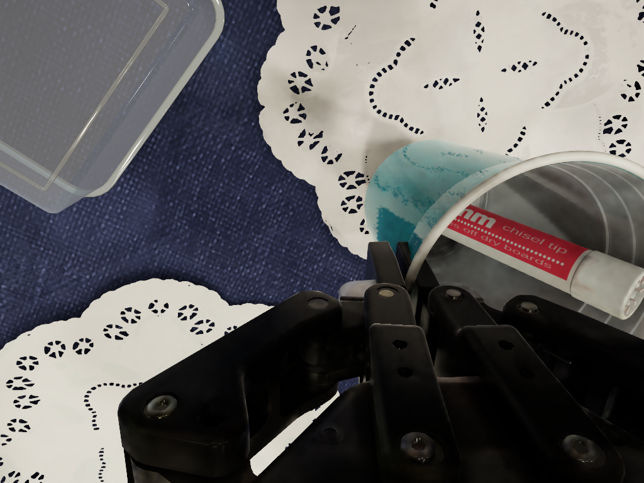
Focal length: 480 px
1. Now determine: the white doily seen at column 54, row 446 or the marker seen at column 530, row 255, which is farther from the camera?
the white doily
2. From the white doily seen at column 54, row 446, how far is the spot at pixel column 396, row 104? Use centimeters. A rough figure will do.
32 cm
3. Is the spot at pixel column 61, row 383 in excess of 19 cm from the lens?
yes
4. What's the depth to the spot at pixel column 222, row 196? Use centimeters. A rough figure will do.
29 cm
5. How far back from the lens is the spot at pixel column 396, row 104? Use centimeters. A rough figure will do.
27 cm
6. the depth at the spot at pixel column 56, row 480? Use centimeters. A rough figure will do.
34 cm
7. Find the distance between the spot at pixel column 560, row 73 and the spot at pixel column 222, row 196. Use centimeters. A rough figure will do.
21 cm
